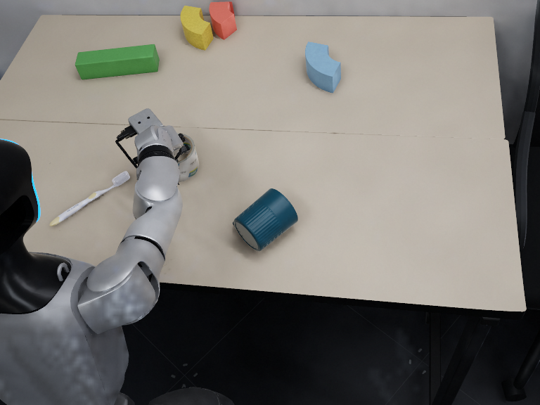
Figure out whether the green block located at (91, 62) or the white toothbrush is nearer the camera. white toothbrush
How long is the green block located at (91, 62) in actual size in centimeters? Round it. 20
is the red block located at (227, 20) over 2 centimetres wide yep
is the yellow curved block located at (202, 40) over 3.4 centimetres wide yep
